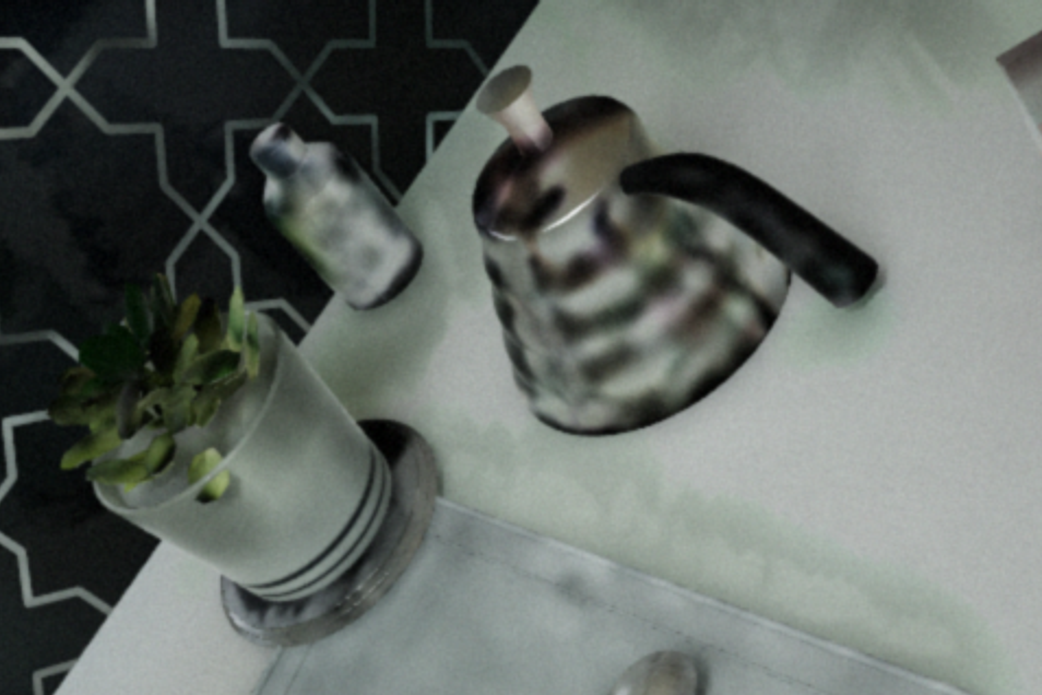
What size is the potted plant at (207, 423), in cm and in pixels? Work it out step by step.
True size ≈ 17.0 cm
Opposite edges: (91, 336), (368, 544)
Size in the image = √((368 - 91)² + (544 - 336)²) = 346 px
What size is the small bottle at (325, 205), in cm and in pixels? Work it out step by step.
True size ≈ 12.3 cm
Opposite edges: (263, 131), (399, 294)
Size in the image = √((399 - 263)² + (294 - 131)²) = 212 px
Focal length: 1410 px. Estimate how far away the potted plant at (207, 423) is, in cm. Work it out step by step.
Depth = focal length × true size / size in the image = 1410 × 17.0 / 346 = 69.3 cm
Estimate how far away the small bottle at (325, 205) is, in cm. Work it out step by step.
Depth = focal length × true size / size in the image = 1410 × 12.3 / 212 = 81.8 cm
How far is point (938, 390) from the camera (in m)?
0.609
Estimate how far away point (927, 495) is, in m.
0.583
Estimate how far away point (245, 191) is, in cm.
83.4
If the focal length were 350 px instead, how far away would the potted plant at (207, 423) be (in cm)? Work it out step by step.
Depth = focal length × true size / size in the image = 350 × 17.0 / 346 = 17.2 cm
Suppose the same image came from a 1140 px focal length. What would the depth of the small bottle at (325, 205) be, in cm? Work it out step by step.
Depth = focal length × true size / size in the image = 1140 × 12.3 / 212 = 66.1 cm
